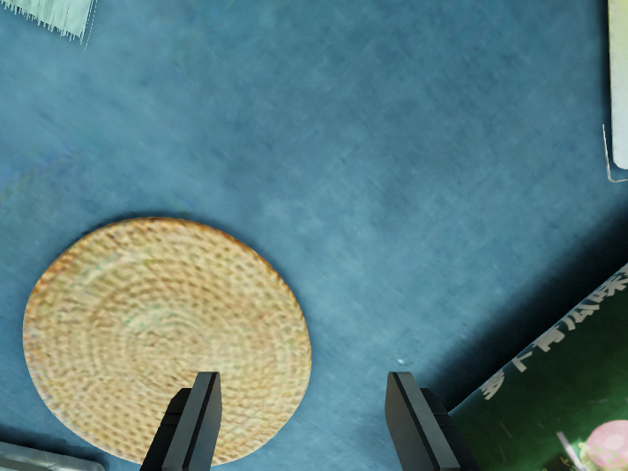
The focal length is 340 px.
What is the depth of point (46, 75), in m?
0.158
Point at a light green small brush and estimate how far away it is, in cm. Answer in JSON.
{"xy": [65, 1], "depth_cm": 14.6}
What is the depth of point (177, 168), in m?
0.168
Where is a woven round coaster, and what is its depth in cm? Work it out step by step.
Position in the image: (107, 370)
Endpoints: (22, 337), (310, 344)
Size in the image = √((310 - 22)² + (344 - 337)²) = 288 px
Physical size ≈ 15.7 cm
Depth = focal length · physical size / size in the image = 340 · 15.7 / 288 = 18.5 cm
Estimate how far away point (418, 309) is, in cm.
18.7
